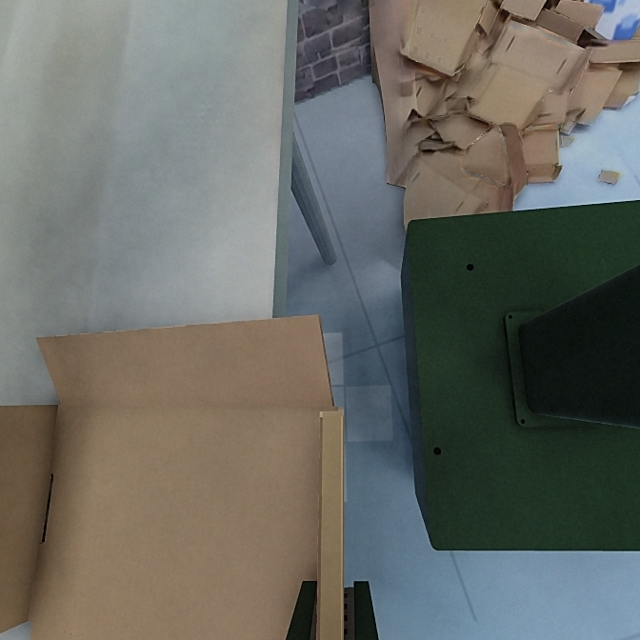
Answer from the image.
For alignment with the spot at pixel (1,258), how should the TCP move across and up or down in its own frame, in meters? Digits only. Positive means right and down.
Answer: (-0.190, -0.134)
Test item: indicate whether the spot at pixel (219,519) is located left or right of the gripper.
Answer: left
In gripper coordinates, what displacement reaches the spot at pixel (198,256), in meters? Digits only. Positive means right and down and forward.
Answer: (-0.074, -0.132, 0.072)
